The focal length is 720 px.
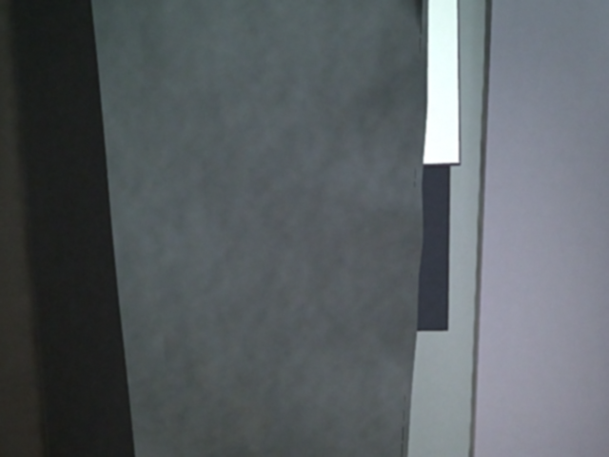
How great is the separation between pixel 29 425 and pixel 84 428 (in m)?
0.02

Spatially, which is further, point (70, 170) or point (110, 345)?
point (110, 345)

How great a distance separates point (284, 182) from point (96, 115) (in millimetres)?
83

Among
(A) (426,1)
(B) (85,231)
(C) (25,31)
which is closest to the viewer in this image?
(A) (426,1)

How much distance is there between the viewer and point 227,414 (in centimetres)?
5.2

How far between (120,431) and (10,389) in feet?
0.15

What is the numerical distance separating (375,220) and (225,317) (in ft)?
0.04

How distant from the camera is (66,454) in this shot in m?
0.10

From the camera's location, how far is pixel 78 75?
11.0 cm

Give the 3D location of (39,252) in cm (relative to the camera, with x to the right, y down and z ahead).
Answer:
(-3.4, 0.3, 9.3)

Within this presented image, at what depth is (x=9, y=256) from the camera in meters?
0.09

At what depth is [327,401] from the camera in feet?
0.17

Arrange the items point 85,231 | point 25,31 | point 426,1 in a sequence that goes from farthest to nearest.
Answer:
point 85,231
point 25,31
point 426,1

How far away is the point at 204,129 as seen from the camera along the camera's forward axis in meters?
0.04

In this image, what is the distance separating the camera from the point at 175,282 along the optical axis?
0.05 meters

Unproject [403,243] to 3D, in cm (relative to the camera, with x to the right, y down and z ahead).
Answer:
(0.7, 0.1, 4.8)

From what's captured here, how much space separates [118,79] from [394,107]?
17 mm

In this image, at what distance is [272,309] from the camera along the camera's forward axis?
4.9cm

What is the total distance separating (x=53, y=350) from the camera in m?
0.10

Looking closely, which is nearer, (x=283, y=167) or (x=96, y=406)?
(x=283, y=167)

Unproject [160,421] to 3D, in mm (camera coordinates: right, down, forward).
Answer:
(-10, 14, 52)

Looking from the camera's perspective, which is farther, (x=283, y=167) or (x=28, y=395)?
(x=28, y=395)
